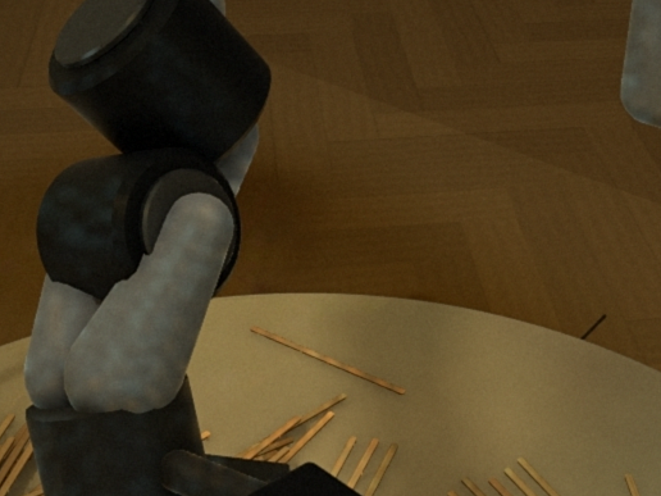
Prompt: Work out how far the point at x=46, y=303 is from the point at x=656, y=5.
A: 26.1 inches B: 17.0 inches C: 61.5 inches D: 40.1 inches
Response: B

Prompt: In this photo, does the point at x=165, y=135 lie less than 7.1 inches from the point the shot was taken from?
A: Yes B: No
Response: B

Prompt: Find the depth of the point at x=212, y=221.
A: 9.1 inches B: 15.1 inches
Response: B

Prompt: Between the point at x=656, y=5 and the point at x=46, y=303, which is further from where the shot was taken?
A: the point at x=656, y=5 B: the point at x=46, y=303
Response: A

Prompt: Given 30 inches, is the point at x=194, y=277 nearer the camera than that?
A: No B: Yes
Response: B

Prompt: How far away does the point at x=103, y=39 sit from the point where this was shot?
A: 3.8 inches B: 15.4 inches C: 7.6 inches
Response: B

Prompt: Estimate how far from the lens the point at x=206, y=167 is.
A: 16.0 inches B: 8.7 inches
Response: A

